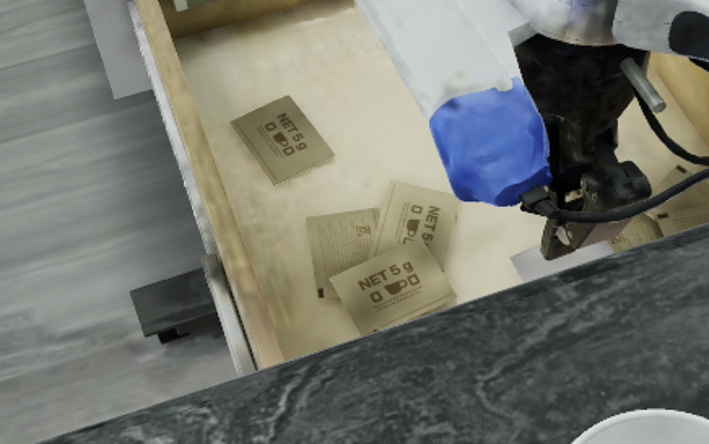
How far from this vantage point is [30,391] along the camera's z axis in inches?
57.56

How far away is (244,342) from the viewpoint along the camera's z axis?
2.020 feet

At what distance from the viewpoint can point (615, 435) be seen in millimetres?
369

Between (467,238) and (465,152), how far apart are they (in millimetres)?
234

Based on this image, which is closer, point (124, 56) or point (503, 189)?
point (503, 189)

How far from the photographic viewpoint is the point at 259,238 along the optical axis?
0.709 metres

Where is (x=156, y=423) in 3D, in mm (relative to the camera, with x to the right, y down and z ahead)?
(-81, 83, 468)

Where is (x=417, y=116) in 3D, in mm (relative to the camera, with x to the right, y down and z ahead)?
(42, -71, 761)

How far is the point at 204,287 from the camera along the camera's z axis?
1447 millimetres

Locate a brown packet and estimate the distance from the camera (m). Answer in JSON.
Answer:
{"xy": [428, 220], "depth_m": 0.705}

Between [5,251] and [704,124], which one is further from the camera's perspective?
[5,251]

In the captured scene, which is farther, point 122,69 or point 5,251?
point 5,251

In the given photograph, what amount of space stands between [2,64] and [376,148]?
3.974 feet

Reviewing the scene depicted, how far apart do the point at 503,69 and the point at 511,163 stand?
4.8cm

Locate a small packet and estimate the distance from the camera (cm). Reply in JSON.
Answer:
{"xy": [350, 246], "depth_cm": 69.9}

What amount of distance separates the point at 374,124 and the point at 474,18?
25.4cm

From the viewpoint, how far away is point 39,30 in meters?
1.838

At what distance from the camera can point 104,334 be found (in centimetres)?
150.6

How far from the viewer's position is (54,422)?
1435mm
